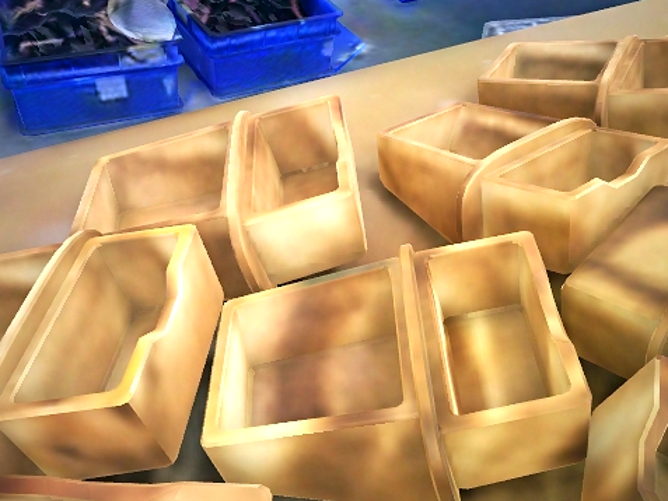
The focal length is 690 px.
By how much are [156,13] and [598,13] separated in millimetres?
1264

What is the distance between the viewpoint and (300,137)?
236 mm

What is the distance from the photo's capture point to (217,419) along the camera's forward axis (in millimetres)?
159

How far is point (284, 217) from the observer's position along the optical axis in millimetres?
191

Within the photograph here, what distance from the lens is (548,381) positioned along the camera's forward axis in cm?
17.1

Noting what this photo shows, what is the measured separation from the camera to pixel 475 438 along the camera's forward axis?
14.7 cm

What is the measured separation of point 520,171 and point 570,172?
1.13 inches

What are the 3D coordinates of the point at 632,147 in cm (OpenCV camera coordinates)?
(9.9, -3.4, 23.0)

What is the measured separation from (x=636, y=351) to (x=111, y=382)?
13.9 cm

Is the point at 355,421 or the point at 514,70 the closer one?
the point at 355,421

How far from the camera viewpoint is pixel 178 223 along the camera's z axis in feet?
0.638

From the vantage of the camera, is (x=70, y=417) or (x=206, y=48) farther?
(x=206, y=48)

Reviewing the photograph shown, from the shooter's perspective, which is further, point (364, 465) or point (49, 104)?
point (49, 104)

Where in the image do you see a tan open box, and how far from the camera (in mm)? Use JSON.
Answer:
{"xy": [296, 419], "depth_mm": 178}

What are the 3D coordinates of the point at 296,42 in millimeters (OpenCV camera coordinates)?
(-92, -504, 1665)

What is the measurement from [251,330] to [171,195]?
0.237ft

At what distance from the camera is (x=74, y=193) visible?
249 mm

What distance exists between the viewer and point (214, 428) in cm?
15.6
